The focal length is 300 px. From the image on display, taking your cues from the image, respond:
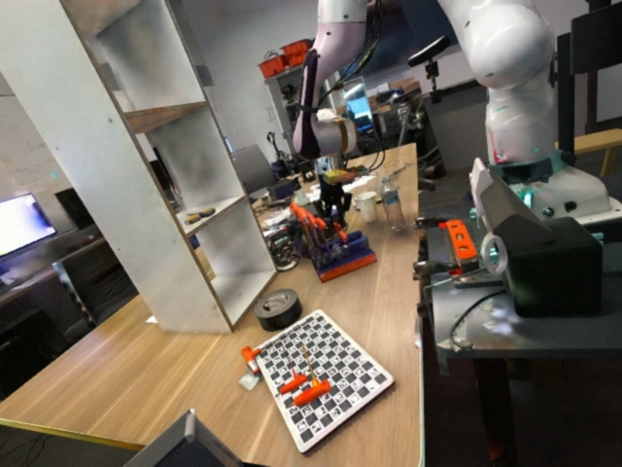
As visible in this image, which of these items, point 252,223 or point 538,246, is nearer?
point 538,246

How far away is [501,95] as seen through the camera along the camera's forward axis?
0.591 metres

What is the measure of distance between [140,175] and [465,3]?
73.1 cm

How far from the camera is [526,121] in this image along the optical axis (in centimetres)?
54.1

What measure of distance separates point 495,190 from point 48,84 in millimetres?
937

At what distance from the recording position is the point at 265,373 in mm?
659

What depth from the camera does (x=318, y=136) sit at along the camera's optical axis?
0.768 m

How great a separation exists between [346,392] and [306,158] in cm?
55.6

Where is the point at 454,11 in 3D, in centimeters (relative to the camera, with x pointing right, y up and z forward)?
(25.1, 38.9, 52.8)

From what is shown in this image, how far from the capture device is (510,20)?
44.8 cm

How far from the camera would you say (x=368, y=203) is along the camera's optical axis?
1.240 meters

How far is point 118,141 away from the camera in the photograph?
2.232ft

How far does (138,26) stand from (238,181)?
505mm

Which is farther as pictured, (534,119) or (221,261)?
(221,261)

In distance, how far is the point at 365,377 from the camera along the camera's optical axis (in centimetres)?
56.8

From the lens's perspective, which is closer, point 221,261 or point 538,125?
point 538,125

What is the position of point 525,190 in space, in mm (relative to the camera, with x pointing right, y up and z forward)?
(412, 83, 580)
